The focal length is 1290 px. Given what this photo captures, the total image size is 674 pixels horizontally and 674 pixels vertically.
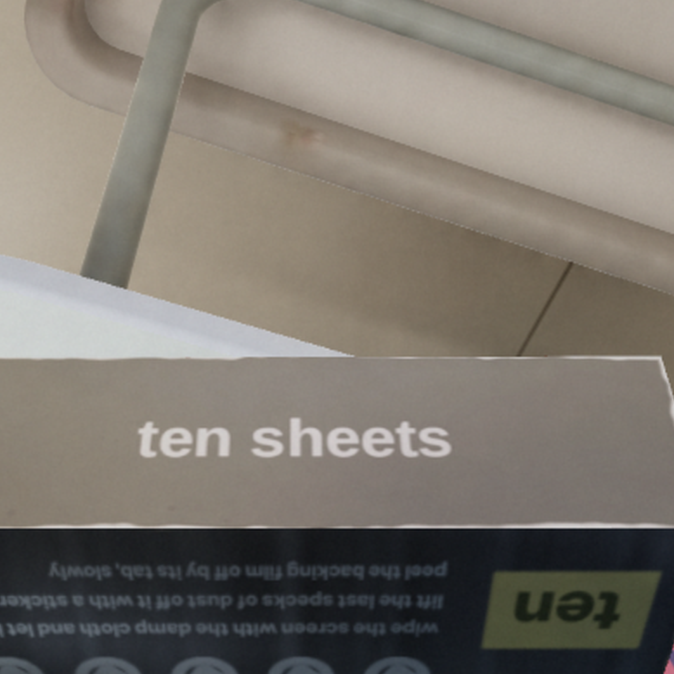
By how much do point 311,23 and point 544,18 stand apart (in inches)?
3.60

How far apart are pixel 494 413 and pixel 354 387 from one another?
0.050 ft

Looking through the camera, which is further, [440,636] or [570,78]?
[570,78]

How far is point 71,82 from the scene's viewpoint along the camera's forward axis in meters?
0.507

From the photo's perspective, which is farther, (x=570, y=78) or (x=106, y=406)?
(x=570, y=78)

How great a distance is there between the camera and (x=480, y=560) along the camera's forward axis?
0.417ft

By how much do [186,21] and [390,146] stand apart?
0.113m

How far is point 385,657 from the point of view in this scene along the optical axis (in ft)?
0.450

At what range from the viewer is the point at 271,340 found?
12.72 inches

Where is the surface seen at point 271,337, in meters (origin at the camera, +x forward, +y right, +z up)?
(0.325, -0.017, 0.000)

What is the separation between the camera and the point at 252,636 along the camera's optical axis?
0.134 meters

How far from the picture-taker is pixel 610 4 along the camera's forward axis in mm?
521

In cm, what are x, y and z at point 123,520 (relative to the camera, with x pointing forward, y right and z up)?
(12.4, -2.1, -1.8)

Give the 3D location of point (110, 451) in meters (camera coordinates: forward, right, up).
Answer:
(0.131, -0.023, -0.012)

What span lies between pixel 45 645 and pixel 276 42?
1.373ft

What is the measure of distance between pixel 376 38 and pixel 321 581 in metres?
0.422

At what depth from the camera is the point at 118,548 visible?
12.5cm

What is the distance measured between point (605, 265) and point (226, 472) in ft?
1.436

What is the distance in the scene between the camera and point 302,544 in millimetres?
125

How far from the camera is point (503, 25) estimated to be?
52.4 cm
